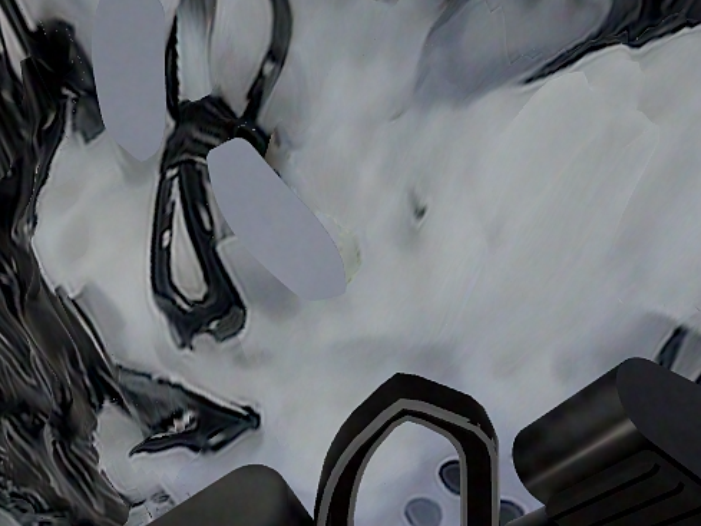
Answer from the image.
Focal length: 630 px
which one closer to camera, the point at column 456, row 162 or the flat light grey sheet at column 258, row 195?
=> The point at column 456, row 162
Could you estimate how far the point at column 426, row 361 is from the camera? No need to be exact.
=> Approx. 22 centimeters
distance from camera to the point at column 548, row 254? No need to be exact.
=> Approx. 15 centimeters
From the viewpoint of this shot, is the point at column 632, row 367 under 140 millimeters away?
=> Yes
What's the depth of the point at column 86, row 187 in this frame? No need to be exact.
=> Approx. 22 centimeters
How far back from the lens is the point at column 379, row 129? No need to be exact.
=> Approx. 17 centimeters
